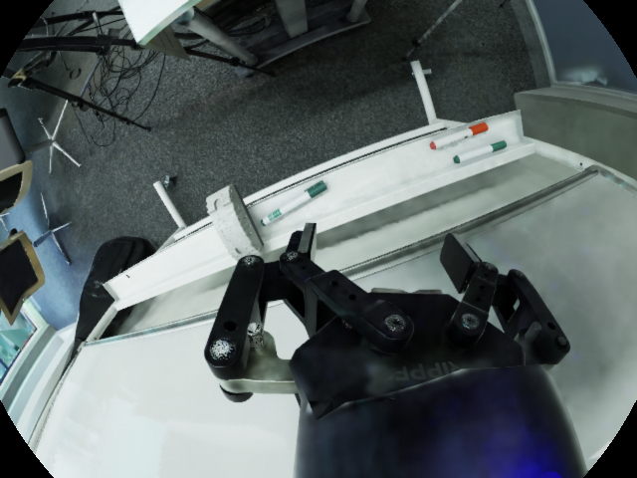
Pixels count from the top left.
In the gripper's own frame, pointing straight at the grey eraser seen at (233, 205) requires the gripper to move down.
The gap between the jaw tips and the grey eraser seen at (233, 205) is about 0.31 metres.
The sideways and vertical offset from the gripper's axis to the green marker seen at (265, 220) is 0.16 metres left and 0.11 metres down.
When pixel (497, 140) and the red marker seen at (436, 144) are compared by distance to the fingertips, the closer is the red marker seen at (436, 144).
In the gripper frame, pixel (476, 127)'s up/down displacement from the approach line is 0.09 metres up.
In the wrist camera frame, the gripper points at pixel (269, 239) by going down.
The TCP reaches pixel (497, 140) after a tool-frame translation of 0.31 metres right, 0.07 metres up and 0.32 metres forward.
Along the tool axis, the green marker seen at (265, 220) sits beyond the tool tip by 0.27 metres.
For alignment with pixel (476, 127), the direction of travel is right.
